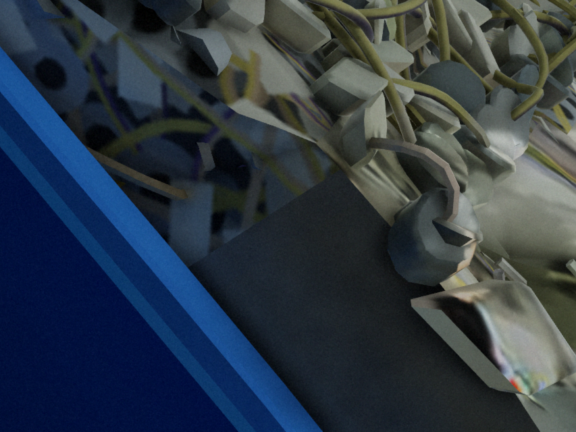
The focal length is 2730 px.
Operator: Tell me how far into the scene pixel (92, 196) sits, measured from the camera.
(A) 103.9 cm
(B) 67.1 cm
(C) 28.1 cm
(D) 43.4 cm
Robot: (B)
Operator: Tell me the distance from the viewpoint to pixel (358, 388).
(A) 130.4 cm
(B) 69.3 cm
(C) 462.3 cm
(D) 245.5 cm
Robot: (B)
Operator: How far away from the viewer does pixel (350, 131) sit?
(A) 144.0 cm
(B) 68.1 cm
(C) 32.2 cm
(D) 304.4 cm
Robot: (B)
Operator: Pixel (145, 193): more than 170 cm from the lens or not?
(A) No
(B) Yes
Robot: (A)
Operator: Is distance camera to pixel (209, 161) smaller than 40 cm?
(A) No
(B) Yes
Robot: (A)
Operator: How far are pixel (145, 193) and pixel (350, 131) from each other?
(A) 5.9 cm
(B) 4.0 cm
Robot: (A)
Operator: What distance separates pixel (59, 186) from the camera?
(A) 46.6 cm
(B) 32.3 cm
(C) 22.3 cm
(D) 67.2 cm
Robot: (D)
